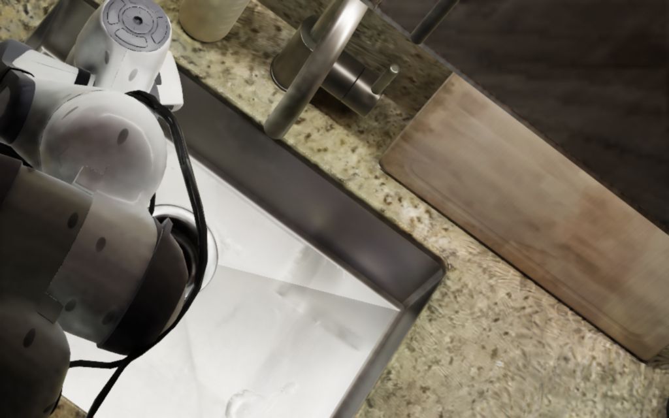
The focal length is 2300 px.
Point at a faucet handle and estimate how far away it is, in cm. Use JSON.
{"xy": [370, 83], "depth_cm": 249.4}
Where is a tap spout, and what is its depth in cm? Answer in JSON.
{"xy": [345, 19], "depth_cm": 219.5}
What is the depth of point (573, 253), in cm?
250.3
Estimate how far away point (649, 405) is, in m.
2.565
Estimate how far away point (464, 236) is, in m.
2.563
